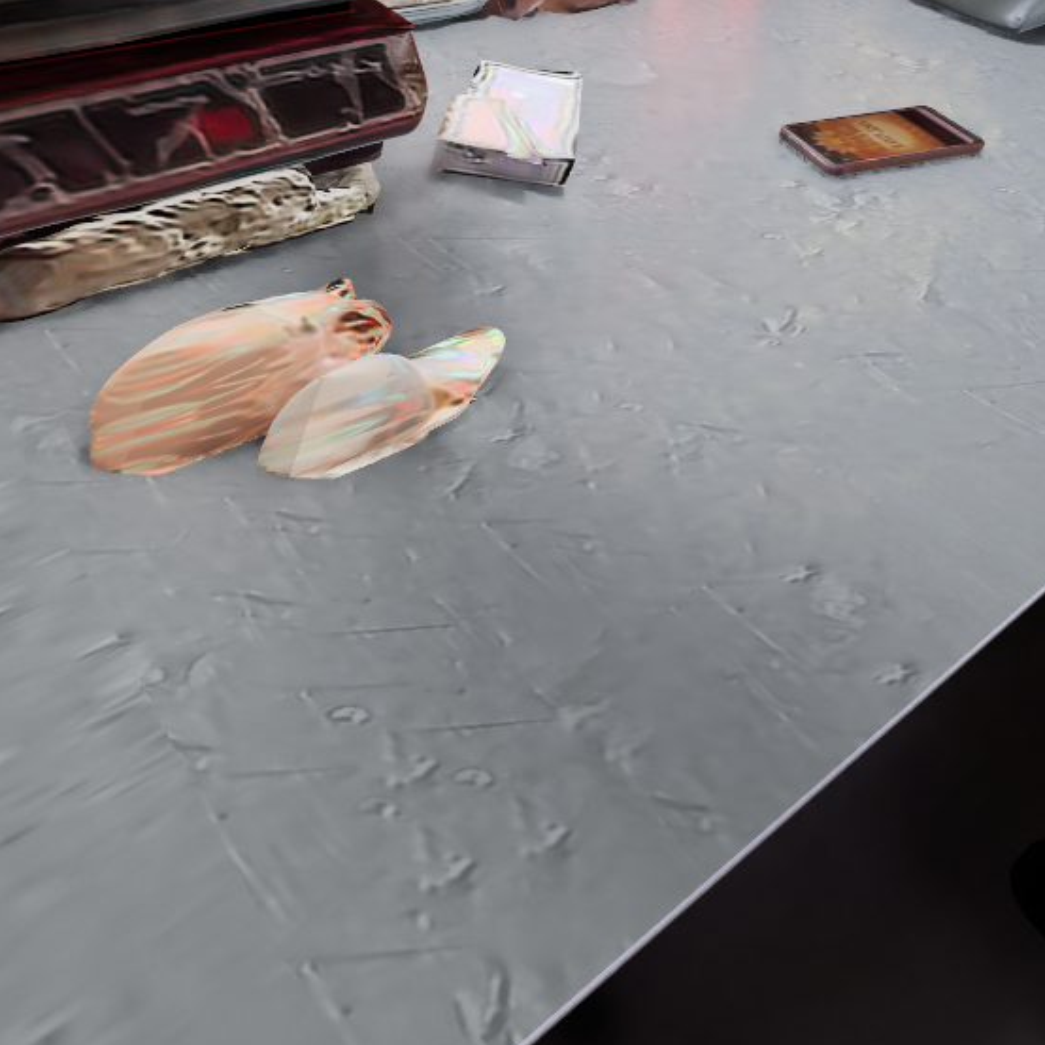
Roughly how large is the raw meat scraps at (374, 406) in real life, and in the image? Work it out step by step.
Physical size ≈ 14.8 cm
Opposite edges: (258, 456), (501, 352)
Apparent size = √((501 − 258)² + (456 − 352)²) = 264 px
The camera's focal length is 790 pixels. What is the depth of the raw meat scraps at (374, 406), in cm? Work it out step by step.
Distance from the camera = focal length × physical size ÷ apparent size = 790 × 14.8 ÷ 264 = 44.3 cm
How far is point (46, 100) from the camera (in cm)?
42.6
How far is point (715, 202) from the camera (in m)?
0.621
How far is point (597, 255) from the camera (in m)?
0.564
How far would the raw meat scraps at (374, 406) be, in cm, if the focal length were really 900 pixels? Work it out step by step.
Distance from the camera = focal length × physical size ÷ apparent size = 900 × 14.8 ÷ 264 = 50.5 cm
